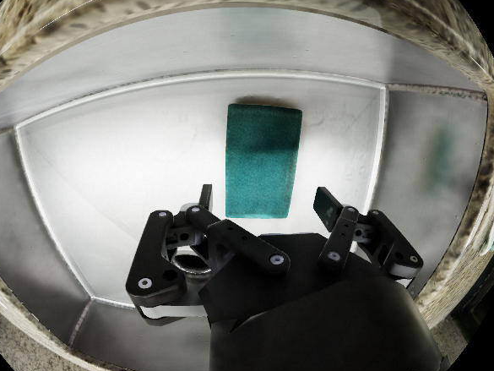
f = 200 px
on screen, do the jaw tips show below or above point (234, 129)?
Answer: below
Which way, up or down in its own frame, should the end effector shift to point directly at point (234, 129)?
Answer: up
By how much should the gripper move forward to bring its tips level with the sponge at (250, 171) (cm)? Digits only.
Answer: 2.7
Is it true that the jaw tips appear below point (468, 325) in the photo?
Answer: no
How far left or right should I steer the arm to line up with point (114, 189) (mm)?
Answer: left: 174
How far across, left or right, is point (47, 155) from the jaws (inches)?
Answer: left: 11.3
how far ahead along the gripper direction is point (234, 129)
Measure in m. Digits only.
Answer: 0.026
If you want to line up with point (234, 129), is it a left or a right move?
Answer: left
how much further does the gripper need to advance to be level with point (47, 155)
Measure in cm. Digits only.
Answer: 4.5
